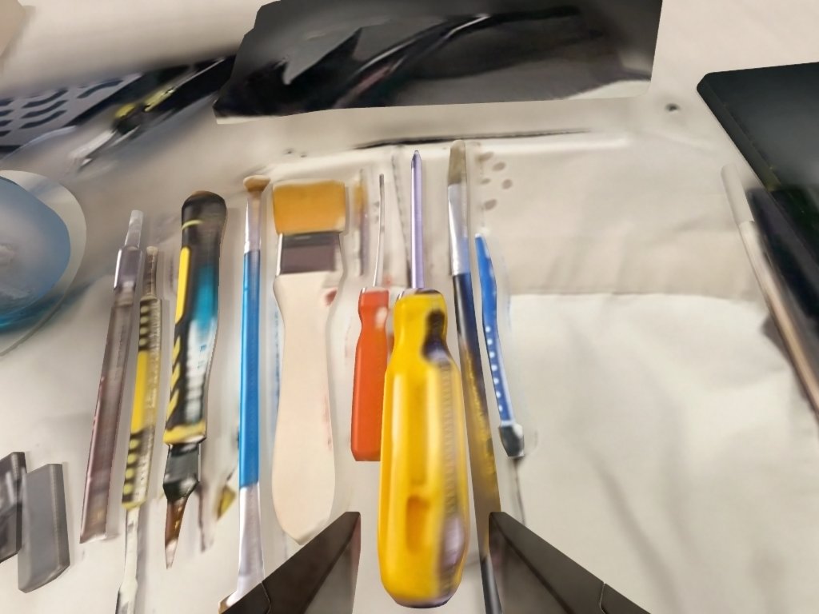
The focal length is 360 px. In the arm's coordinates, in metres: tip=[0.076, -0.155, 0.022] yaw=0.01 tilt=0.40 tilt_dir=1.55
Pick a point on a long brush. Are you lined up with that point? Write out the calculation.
Long brush: pixel (486, 484)
Going straight down, the gripper lands at: (423, 528)
Error right in the picture ≈ 0.022 m
Error up in the picture ≈ 0.010 m
Picture right, in the arm's axes = (cos(yaw), sin(yaw)) = (cos(0.01), sin(0.01)) = (1.000, 0.010)
Picture up, in the arm's axes = (-sin(yaw), cos(yaw)) = (-0.010, 1.000)
Move = error right × picture right + error up × picture up = 0.022 × (1.000, 0.010) + 0.010 × (-0.010, 1.000) = (0.022, 0.010) m
Goal = tip + move = (0.076, -0.155) + (0.022, 0.010) = (0.098, -0.145) m
Length of the move = √(0.022² + 0.010²) = 0.024 m
Lined up (within 0.02 m)? 0.024 ≥ 0.02, so no
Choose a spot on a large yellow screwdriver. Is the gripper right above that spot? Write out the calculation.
Large yellow screwdriver: pixel (441, 520)
Going straight down, the gripper lands at: (423, 528)
Error right in the picture ≈ 0.005 m
Error up in the picture ≈ 0.002 m
Picture right, in the arm's axes = (cos(yaw), sin(yaw)) = (cos(0.01), sin(0.01)) = (1.000, 0.010)
Picture up, in the arm's axes = (-sin(yaw), cos(yaw)) = (-0.010, 1.000)
Move = error right × picture right + error up × picture up = 0.005 × (1.000, 0.010) + 0.002 × (-0.010, 1.000) = (0.005, 0.002) m
Goal = tip + move = (0.076, -0.155) + (0.005, 0.002) = (0.081, -0.153) m
Length of the move = √(0.005² + 0.002²) = 0.005 m
Lined up (within 0.02 m)? 0.005 < 0.02, so yes
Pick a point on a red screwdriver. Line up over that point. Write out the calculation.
Red screwdriver: pixel (365, 408)
Going straight down, the gripper lands at: (423, 528)
Error right in the picture ≈ -0.020 m
Error up in the picture ≈ 0.034 m
Picture right, in the arm's axes = (cos(yaw), sin(yaw)) = (cos(0.01), sin(0.01)) = (1.000, 0.010)
Picture up, in the arm's axes = (-sin(yaw), cos(yaw)) = (-0.010, 1.000)
Move = error right × picture right + error up × picture up = -0.020 × (1.000, 0.010) + 0.034 × (-0.010, 1.000) = (-0.020, 0.034) m
Goal = tip + move = (0.076, -0.155) + (-0.020, 0.034) = (0.056, -0.121) m
Length of the move = √((-0.020)² + 0.034²) = 0.039 m
Lined up to begin with (within 0.02 m)? 0.039 ≥ 0.02, so no
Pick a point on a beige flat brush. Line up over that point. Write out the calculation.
Beige flat brush: pixel (297, 509)
Going straight down, the gripper lands at: (423, 528)
Error right in the picture ≈ -0.041 m
Error up in the picture ≈ 0.002 m
Picture right, in the arm's axes = (cos(yaw), sin(yaw)) = (cos(0.01), sin(0.01)) = (1.000, 0.010)
Picture up, in the arm's axes = (-sin(yaw), cos(yaw)) = (-0.010, 1.000)
Move = error right × picture right + error up × picture up = -0.041 × (1.000, 0.010) + 0.002 × (-0.010, 1.000) = (-0.041, 0.002) m
Goal = tip + move = (0.076, -0.155) + (-0.041, 0.002) = (0.035, -0.153) m
Length of the move = √((-0.041)² + 0.002²) = 0.041 m
Lined up to begin with (within 0.02 m)? 0.041 ≥ 0.02, so no
